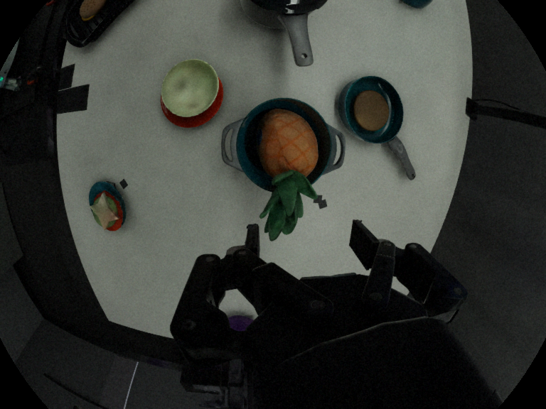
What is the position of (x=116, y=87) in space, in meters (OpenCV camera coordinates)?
(-0.266, -0.199, 0.247)

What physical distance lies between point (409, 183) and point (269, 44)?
14.18 inches

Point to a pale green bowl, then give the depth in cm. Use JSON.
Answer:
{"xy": [190, 94], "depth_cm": 26.6}

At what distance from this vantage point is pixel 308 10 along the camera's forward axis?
17.2cm

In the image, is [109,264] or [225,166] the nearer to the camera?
[225,166]

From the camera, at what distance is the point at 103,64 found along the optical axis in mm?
224

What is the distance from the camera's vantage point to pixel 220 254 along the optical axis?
1.243 ft

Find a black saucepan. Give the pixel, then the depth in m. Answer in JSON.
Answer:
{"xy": [296, 28], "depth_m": 0.190}

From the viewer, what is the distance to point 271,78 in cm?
27.4

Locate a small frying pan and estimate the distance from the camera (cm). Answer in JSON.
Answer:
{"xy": [392, 95], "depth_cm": 28.2}

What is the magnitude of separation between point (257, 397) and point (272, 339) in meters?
0.024

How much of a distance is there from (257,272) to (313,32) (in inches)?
13.65

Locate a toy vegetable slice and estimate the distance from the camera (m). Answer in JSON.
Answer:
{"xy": [114, 206], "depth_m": 0.299}

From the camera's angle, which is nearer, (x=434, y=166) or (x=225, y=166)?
(x=225, y=166)

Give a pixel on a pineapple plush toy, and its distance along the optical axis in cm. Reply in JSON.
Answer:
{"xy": [291, 152], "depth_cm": 22.5}

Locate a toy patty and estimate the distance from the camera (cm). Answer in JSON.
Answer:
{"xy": [367, 107], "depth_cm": 28.3}

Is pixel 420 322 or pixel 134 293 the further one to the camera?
pixel 134 293

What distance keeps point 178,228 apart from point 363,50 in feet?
1.475

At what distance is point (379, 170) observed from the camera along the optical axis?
34.2 cm

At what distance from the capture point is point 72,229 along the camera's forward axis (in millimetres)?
332

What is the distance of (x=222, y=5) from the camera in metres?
0.217

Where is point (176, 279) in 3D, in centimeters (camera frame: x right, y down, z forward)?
(-20.6, 16.0, 39.6)

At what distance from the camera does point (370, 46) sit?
257mm
